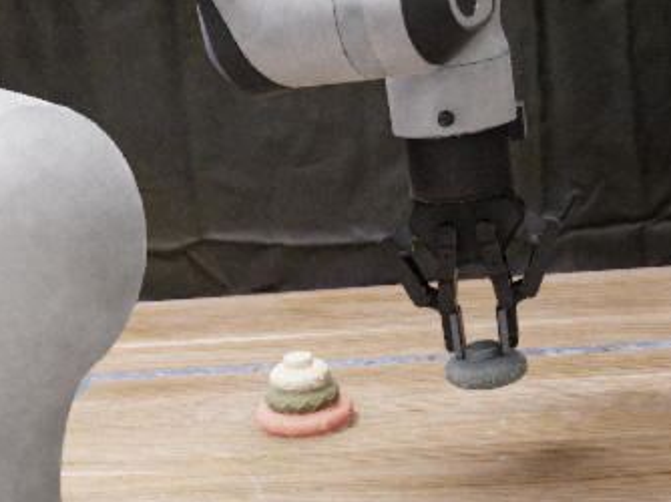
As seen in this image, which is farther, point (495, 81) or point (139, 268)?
point (495, 81)

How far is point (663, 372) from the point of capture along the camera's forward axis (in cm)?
116.1

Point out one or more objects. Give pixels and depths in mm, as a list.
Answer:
- small cream ring (304, 368): 1119 mm
- red ring (346, 406): 1128 mm
- green ring (294, 406): 1107 mm
- blue grey ring (479, 370): 950 mm

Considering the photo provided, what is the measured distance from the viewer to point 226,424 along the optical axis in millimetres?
1162

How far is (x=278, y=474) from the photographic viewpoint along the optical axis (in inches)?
40.97

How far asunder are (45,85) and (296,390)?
0.594m

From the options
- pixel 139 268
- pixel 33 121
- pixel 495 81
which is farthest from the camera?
pixel 495 81

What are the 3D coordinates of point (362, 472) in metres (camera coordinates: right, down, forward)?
(0.021, 0.176, 1.026)

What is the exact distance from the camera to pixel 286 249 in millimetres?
1549

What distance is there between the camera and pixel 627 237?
147.9 cm

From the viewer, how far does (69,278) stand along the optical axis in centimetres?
39.3

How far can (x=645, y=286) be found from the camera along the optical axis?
141.3 cm

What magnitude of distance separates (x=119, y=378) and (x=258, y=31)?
593 millimetres

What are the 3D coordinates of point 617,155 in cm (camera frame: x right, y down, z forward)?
(31.0, -10.5, 144.9)

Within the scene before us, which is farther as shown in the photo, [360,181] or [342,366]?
[360,181]

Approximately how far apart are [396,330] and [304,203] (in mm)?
232

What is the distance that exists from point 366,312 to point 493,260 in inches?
20.35

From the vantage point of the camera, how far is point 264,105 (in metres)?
1.486
